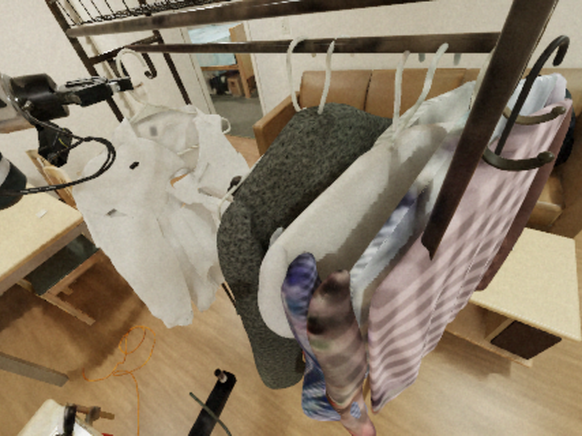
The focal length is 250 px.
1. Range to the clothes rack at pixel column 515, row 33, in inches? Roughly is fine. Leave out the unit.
6
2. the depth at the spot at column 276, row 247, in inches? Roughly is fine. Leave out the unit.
13
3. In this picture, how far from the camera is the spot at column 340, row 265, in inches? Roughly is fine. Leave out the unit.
17
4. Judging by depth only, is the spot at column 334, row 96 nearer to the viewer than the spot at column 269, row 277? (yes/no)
no
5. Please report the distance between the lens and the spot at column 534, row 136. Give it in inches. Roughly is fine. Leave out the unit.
13
